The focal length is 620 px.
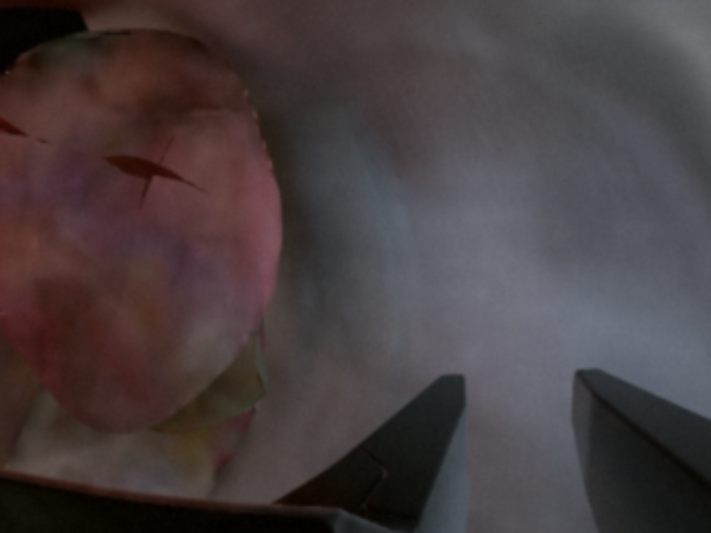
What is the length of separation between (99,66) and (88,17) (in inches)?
1.82

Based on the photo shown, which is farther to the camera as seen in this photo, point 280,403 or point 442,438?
point 280,403

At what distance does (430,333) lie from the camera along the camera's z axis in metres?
0.171

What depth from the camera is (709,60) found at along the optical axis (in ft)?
0.250

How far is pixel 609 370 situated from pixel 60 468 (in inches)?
7.69

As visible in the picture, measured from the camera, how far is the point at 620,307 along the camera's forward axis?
0.379 ft

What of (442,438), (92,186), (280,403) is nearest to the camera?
(442,438)

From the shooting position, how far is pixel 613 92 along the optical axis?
9.4 cm

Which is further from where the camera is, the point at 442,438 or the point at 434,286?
the point at 434,286

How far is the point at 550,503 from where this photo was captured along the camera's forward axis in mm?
131

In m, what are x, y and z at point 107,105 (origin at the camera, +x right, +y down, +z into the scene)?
(-0.071, -0.043, 0.161)

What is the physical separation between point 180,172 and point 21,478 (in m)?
0.126

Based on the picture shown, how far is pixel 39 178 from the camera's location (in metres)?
0.157

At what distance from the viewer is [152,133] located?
15.3 cm

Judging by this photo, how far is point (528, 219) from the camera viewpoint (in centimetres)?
12.9

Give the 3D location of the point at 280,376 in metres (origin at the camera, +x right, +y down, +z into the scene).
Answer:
(-0.030, 0.044, 0.244)

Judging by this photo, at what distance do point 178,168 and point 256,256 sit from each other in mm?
32
